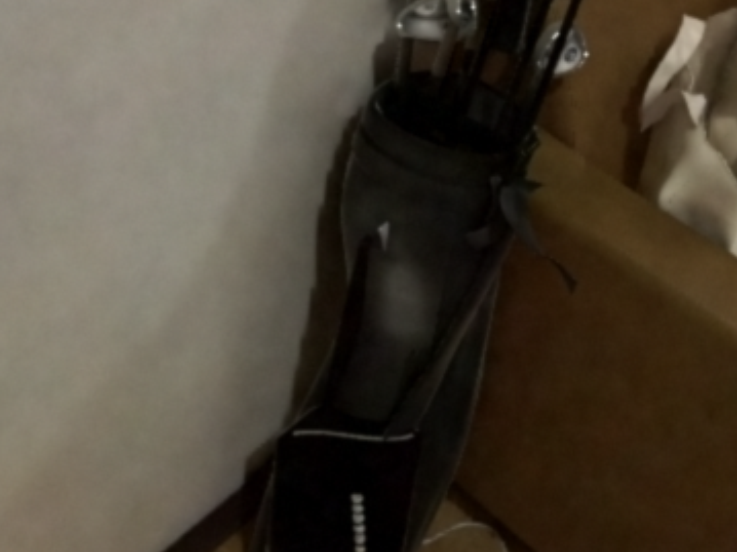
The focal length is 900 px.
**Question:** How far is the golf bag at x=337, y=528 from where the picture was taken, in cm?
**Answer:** Roughly 113.8 cm.

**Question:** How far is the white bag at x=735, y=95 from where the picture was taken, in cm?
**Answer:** Roughly 118.8 cm.

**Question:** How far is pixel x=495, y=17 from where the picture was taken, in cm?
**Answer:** Roughly 85.9 cm.

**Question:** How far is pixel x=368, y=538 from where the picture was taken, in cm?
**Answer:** Roughly 113.9 cm.

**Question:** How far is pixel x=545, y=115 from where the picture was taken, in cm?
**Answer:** Roughly 103.2 cm.

